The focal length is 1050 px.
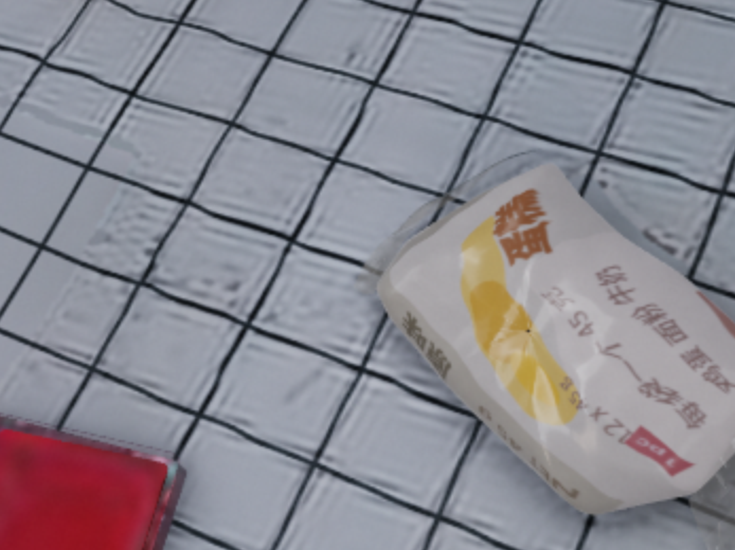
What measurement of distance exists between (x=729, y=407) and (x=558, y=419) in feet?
0.179

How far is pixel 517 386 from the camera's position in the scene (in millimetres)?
337

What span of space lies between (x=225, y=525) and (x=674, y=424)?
0.157 m

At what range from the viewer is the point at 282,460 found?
37.2 cm

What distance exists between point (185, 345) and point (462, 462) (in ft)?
0.375

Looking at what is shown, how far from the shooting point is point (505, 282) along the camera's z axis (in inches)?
13.70

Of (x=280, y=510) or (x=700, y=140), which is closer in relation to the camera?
(x=280, y=510)

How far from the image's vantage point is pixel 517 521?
35.0 cm

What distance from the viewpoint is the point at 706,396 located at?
12.95 inches

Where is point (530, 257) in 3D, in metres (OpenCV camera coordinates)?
(0.054, -0.006, 0.349)

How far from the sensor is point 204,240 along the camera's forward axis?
414 mm

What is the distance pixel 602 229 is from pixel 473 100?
0.089 m

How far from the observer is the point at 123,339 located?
401 millimetres

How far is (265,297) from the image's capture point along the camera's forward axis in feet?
1.312

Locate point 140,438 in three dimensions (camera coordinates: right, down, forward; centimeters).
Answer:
(-8.3, 6.0, 38.3)

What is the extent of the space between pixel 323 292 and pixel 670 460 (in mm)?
142

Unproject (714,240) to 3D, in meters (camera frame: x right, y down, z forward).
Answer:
(0.127, -0.013, 0.383)

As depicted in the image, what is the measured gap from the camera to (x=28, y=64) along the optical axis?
0.465 meters

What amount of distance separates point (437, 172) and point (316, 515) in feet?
0.463
